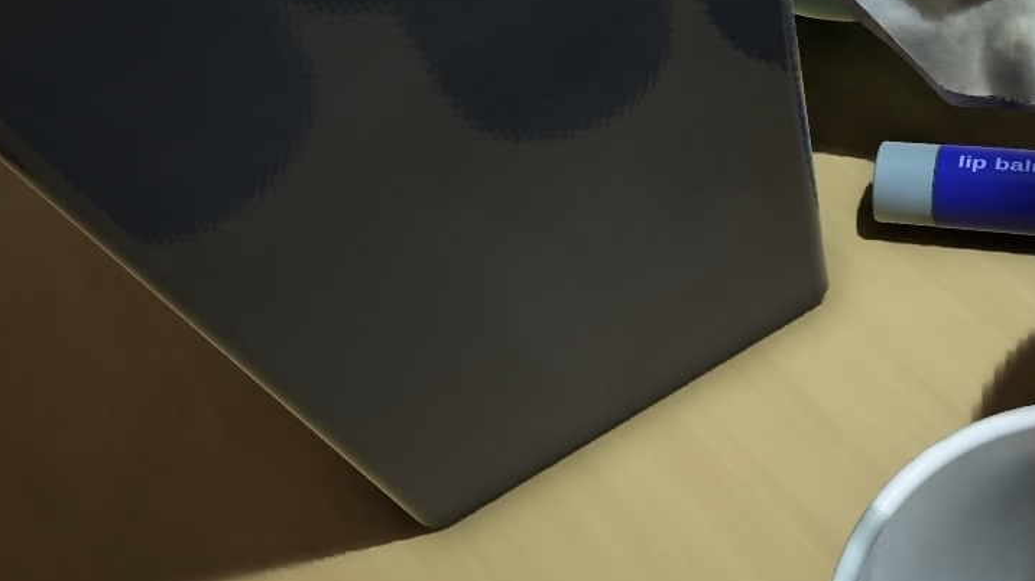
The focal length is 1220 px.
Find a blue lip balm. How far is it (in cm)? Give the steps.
Position in the image: (1027, 194)
Edges: (994, 231), (1001, 148)
Apparent span = √((1001 - 994)² + (231 - 148)²) = 83 px
Physical span ≈ 2.0 cm
Depth = focal length · physical span / apparent span = 1220 · 2.0 / 83 = 29.4 cm
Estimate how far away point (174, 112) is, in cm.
17.3
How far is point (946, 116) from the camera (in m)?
0.328
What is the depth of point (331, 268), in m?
0.209
